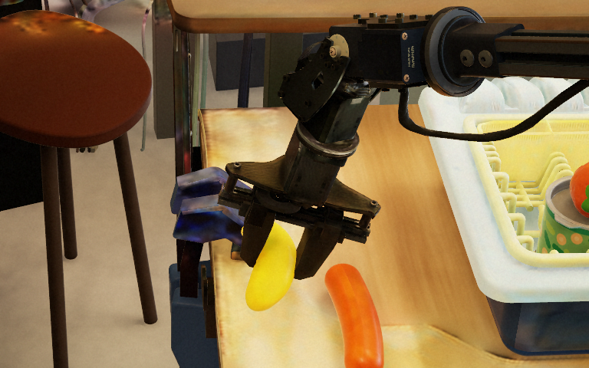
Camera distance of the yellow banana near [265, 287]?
830 mm
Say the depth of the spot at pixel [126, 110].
1716 mm
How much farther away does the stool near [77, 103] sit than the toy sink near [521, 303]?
857 mm
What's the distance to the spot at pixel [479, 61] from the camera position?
672 mm
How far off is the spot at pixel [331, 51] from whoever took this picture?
746 mm
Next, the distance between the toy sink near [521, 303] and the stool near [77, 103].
980 mm
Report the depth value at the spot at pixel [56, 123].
1680 mm
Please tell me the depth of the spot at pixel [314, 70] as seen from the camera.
762 mm
